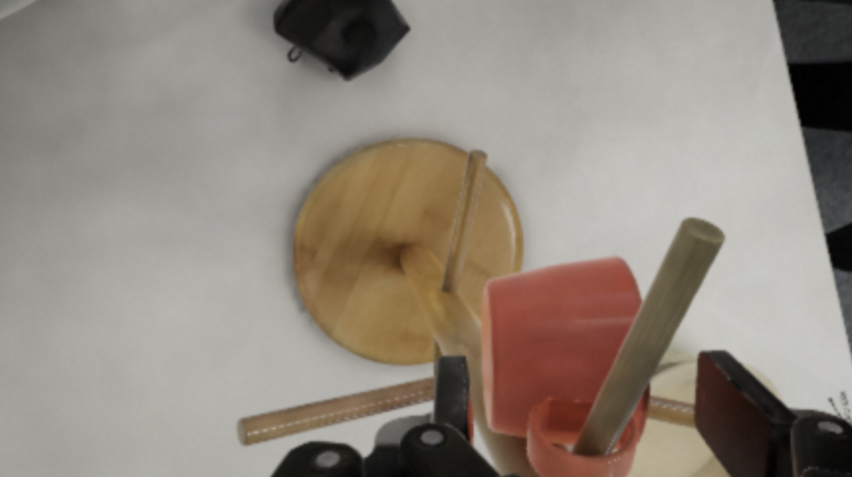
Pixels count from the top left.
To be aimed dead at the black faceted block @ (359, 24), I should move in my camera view up.
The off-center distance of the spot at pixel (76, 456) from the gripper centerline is 11.6 inches to the left.
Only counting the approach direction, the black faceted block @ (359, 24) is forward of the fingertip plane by 9.5 inches.
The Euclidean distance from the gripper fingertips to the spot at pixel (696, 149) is 14.7 inches.
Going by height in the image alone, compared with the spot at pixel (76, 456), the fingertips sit higher.
